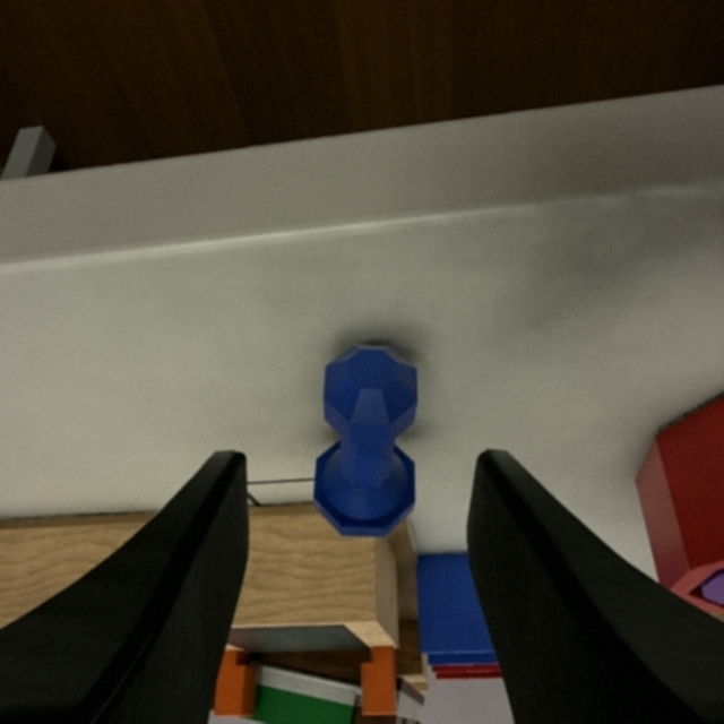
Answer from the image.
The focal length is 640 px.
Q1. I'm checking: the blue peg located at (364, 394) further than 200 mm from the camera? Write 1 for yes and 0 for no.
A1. 0

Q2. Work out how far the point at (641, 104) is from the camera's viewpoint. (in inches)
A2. I'd estimate 4.5 in.

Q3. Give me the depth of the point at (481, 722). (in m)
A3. 0.578 m, roughly.

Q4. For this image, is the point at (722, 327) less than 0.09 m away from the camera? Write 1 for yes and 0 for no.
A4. 0

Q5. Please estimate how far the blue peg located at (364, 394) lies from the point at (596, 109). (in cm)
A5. The distance is about 6.8 cm.

